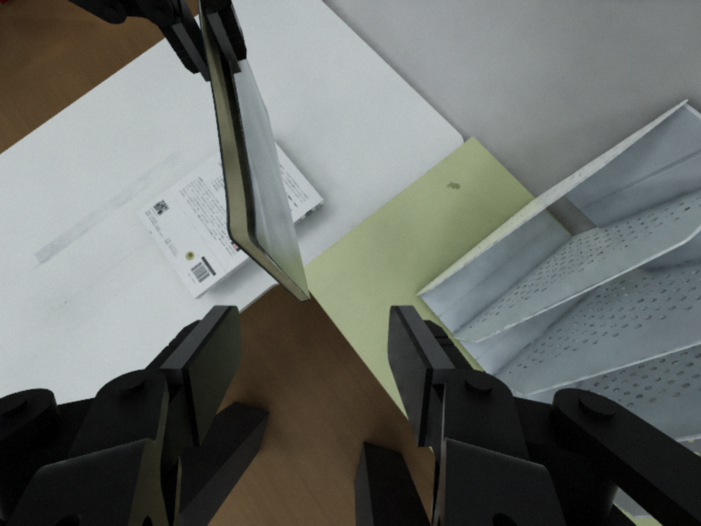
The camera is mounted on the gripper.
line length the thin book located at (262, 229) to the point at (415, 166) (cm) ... 47.5
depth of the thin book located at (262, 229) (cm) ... 13.8
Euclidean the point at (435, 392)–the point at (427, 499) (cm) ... 131.6
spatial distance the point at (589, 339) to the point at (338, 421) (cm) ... 94.1
